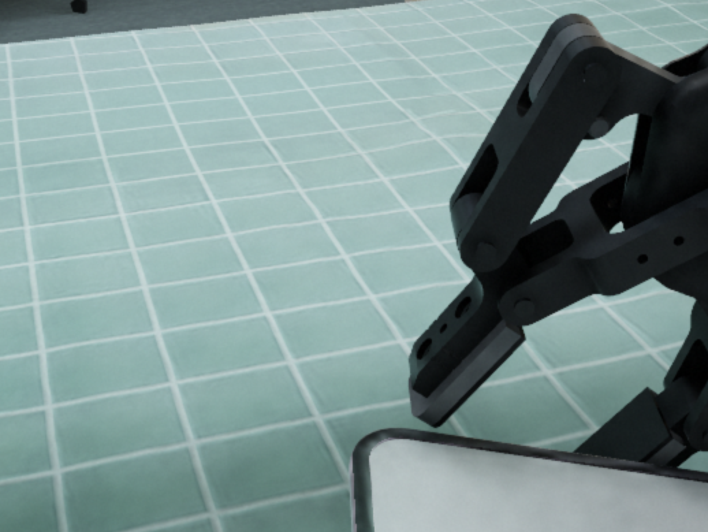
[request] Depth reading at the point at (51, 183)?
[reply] Its depth is about 558 millimetres.
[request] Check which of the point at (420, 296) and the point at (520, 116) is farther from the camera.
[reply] the point at (420, 296)
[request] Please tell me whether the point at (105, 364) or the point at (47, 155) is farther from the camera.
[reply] Looks like the point at (47, 155).
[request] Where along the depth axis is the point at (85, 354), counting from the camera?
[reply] Approximately 415 millimetres.
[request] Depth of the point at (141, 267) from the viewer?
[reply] It's about 479 millimetres away.
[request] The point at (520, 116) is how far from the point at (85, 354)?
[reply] It comes to 242 millimetres.
